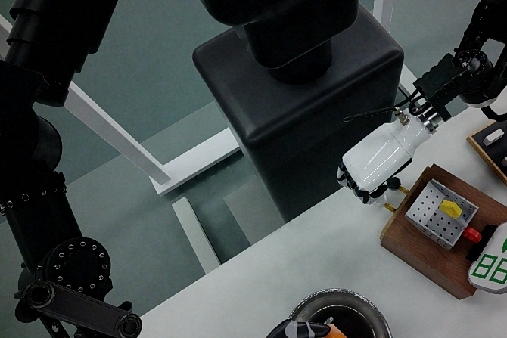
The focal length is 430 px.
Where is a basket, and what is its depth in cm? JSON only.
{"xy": [446, 206], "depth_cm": 60.8}
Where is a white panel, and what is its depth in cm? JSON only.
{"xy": [491, 270], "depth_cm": 60.1}
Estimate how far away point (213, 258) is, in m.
1.545
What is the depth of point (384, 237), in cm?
69.7
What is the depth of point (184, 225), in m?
1.606
